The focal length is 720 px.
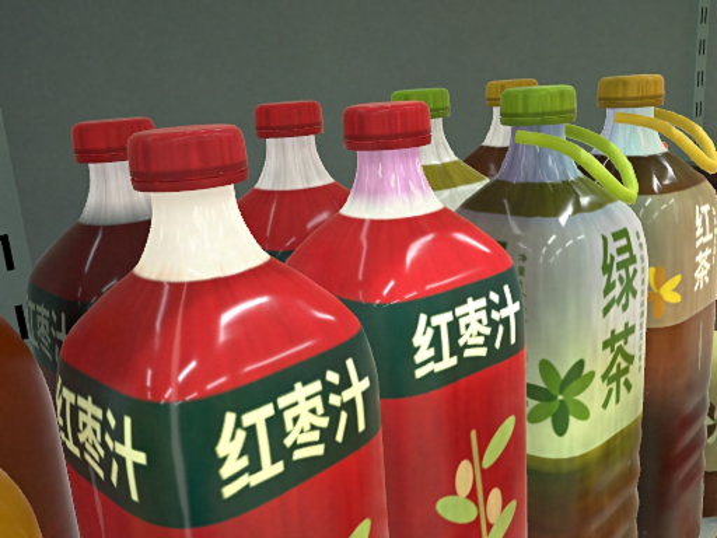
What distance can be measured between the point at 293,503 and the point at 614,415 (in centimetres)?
19.6

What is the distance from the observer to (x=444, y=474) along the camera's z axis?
0.900ft

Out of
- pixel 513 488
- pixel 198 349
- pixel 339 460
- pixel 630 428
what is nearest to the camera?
pixel 198 349

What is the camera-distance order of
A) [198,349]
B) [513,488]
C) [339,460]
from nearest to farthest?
[198,349] < [339,460] < [513,488]

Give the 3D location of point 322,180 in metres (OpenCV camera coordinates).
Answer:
(-0.018, -0.046, 0.370)

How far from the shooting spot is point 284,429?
0.664 feet

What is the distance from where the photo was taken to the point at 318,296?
0.225m

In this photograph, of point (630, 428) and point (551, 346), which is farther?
point (630, 428)

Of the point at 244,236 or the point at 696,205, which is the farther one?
the point at 696,205

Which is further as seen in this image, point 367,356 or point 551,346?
point 551,346

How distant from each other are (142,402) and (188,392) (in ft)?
0.043

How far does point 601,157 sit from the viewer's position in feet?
1.322

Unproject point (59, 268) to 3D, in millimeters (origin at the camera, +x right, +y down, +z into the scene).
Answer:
(-125, 0, 299)

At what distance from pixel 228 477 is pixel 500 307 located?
0.132 metres

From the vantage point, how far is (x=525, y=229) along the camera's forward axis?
1.042ft

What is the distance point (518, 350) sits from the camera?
0.292 m

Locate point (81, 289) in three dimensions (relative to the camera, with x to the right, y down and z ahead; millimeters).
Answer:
(-110, 8, 284)

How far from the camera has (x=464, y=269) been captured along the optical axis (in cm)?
27.1

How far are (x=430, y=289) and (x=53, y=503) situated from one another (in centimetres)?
16.7

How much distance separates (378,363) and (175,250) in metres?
0.086

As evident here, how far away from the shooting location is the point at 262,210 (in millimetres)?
357

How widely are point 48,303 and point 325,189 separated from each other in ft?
0.467

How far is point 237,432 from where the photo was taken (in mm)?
192
